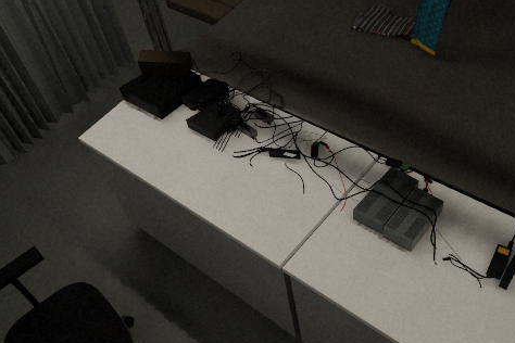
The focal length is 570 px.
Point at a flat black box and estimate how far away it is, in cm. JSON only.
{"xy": [211, 125], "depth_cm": 241.1}
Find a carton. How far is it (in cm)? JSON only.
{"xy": [151, 66], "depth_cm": 260.9}
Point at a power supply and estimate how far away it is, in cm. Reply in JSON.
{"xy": [405, 232], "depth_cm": 192.0}
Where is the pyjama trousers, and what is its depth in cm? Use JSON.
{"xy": [428, 33], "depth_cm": 237.6}
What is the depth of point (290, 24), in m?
2.782
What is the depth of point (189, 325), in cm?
276.7
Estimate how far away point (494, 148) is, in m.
2.119
